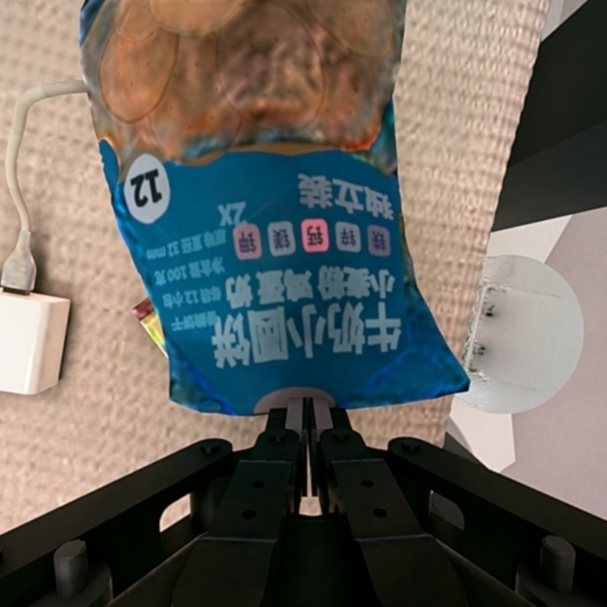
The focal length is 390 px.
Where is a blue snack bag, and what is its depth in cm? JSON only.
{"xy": [285, 140], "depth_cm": 11.5}
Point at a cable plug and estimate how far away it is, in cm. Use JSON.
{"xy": [17, 276], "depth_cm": 21.2}
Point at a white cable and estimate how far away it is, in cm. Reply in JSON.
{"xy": [60, 90], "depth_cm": 14.5}
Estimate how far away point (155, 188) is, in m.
0.124
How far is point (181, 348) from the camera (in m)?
0.139
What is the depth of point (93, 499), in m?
0.082
